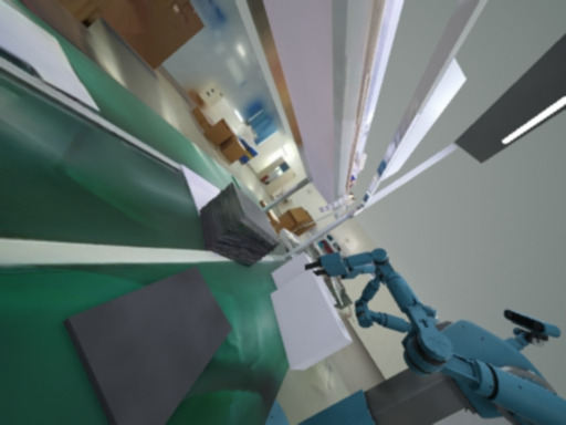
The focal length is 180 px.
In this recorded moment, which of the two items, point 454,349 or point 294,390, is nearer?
point 454,349

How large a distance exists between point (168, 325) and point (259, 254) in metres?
0.417

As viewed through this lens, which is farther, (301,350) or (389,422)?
(389,422)

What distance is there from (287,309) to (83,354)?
0.603 meters

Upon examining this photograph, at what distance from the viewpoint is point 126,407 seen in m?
0.222

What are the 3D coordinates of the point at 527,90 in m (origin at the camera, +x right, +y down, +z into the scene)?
(1.155, -0.576, 0.833)

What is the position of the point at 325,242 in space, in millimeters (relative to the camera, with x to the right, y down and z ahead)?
(654, 467, 2713)

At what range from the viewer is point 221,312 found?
0.459 m

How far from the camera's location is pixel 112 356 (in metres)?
0.238

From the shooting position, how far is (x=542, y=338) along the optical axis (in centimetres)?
67.8

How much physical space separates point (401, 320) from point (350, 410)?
57.7cm

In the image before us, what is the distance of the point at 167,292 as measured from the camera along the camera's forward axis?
362mm

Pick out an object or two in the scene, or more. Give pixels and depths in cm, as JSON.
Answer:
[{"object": "white box", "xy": [317, 321], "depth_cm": 63.5}]

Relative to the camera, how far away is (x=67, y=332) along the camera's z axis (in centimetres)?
22.4

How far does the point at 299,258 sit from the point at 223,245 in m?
0.456

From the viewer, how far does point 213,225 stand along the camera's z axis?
1.970ft

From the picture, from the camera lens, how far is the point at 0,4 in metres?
0.435

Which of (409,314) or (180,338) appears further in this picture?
(409,314)
